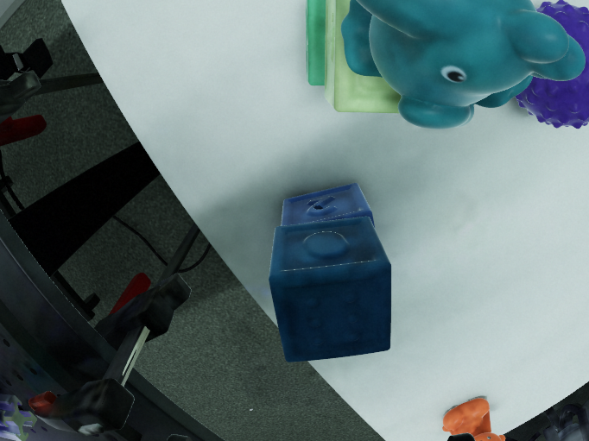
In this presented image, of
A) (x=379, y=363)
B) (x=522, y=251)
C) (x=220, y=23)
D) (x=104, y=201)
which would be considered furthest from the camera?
(x=104, y=201)

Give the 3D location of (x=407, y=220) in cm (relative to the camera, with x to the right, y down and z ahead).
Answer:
(8.4, 0.1, 26.0)

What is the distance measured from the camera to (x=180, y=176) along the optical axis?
9.74 inches

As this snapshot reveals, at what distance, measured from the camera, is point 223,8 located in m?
0.200

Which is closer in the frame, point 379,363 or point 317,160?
point 317,160

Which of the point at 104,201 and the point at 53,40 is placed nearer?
the point at 104,201

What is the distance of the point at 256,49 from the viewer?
21.1cm

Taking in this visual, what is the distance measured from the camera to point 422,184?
0.813 feet

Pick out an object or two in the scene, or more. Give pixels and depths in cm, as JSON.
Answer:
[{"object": "dark blue block", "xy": [311, 275], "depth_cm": 15.3}, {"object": "teal toy", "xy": [396, 23], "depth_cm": 6.3}]

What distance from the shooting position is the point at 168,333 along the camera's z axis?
3.727 ft

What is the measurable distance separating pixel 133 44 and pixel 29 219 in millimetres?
178

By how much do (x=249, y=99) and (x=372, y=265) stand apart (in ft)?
0.455

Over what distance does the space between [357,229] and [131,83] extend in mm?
180

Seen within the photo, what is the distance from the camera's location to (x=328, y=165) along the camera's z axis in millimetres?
243

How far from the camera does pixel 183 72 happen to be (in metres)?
0.217

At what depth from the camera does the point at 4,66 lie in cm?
22.8

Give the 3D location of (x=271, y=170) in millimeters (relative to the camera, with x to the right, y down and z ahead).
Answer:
(-16, -34, 245)

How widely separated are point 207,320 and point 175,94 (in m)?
0.991
